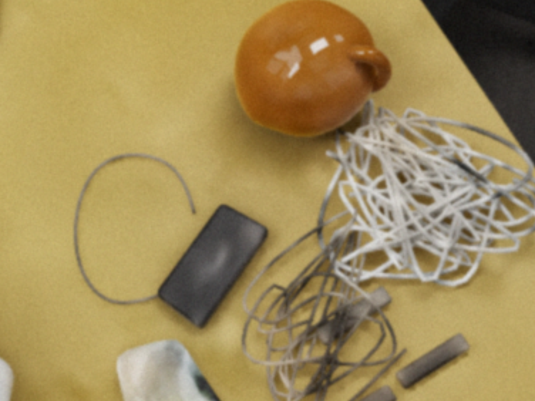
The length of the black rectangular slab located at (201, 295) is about 9 cm.
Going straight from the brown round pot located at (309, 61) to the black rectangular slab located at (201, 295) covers 19 cm.
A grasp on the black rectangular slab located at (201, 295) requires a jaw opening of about 4 cm.
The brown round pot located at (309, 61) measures 11 cm across.
